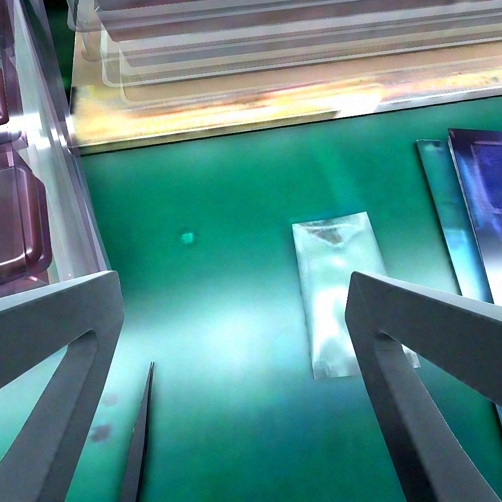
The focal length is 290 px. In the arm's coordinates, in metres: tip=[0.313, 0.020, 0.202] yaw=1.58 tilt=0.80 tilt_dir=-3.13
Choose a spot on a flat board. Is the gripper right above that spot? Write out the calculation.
Flat board: at (376, 93)
Where the gripper would land: (234, 333)
Offset right in the picture ≈ 0.123 m
Offset up in the picture ≈ 0.194 m
Picture right, in the arm's axes = (cos(yaw), sin(yaw)) = (cos(1.58), sin(1.58)) = (-0.009, 1.000)
Picture up, in the arm's axes = (-sin(yaw), cos(yaw)) = (-1.000, -0.009)
Move = offset right × picture right + offset up × picture up = 0.123 × (-0.009, 1.000) + 0.194 × (-1.000, -0.009) = (-0.195, 0.121) m
Goal = tip + move = (0.313, 0.020) + (-0.195, 0.121) = (0.118, 0.141) m
Length of the move = √((-0.195)² + 0.121²) = 0.229 m
Lined up (within 0.02 m)? 0.229 ≥ 0.02, so no
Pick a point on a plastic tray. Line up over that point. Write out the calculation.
Plastic tray: at (43, 185)
Where the gripper would land: (234, 333)
Offset right in the picture ≈ -0.085 m
Offset up in the picture ≈ 0.055 m
Picture right, in the arm's axes = (cos(yaw), sin(yaw)) = (cos(1.58), sin(1.58)) = (-0.009, 1.000)
Picture up, in the arm's axes = (-sin(yaw), cos(yaw)) = (-1.000, -0.009)
Move = offset right × picture right + offset up × picture up = -0.085 × (-0.009, 1.000) + 0.055 × (-1.000, -0.009) = (-0.054, -0.085) m
Goal = tip + move = (0.313, 0.020) + (-0.054, -0.085) = (0.259, -0.065) m
Length of the move = √((-0.054)² + (-0.085)²) = 0.101 m
Lined up already (within 0.02 m)? 0.101 ≥ 0.02, so no
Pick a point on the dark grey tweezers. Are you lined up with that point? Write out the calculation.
Dark grey tweezers: at (141, 424)
Where the gripper would land: (234, 333)
Offset right in the picture ≈ -0.050 m
Offset up in the picture ≈ -0.047 m
Picture right, in the arm's axes = (cos(yaw), sin(yaw)) = (cos(1.58), sin(1.58)) = (-0.009, 1.000)
Picture up, in the arm's axes = (-sin(yaw), cos(yaw)) = (-1.000, -0.009)
Move = offset right × picture right + offset up × picture up = -0.050 × (-0.009, 1.000) + (-0.047) × (-1.000, -0.009) = (0.047, -0.050) m
Goal = tip + move = (0.313, 0.020) + (0.047, -0.050) = (0.360, -0.030) m
Length of the move = √(0.047² + (-0.050)²) = 0.069 m
Lined up (within 0.02 m)? 0.069 ≥ 0.02, so no
